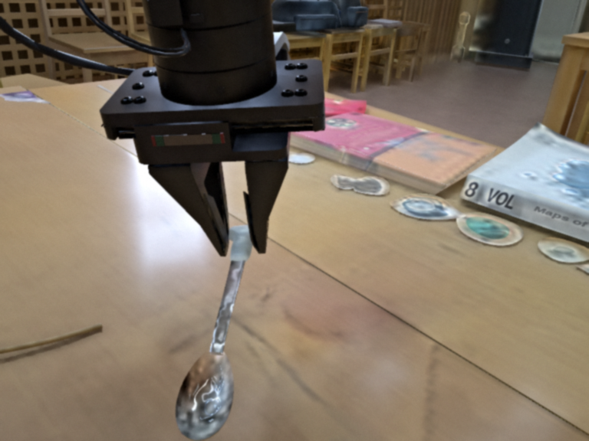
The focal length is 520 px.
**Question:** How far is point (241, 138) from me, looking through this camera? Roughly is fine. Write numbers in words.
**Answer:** Twenty-five centimetres.

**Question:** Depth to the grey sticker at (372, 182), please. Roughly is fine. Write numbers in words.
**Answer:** Fifty-nine centimetres.

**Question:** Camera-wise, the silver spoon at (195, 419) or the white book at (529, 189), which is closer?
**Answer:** The silver spoon.

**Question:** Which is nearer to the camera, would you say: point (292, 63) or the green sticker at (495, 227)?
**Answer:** Point (292, 63).

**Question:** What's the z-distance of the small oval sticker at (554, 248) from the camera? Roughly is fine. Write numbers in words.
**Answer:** Forty-eight centimetres.

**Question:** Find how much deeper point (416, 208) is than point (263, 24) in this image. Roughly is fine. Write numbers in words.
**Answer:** Thirty-one centimetres.

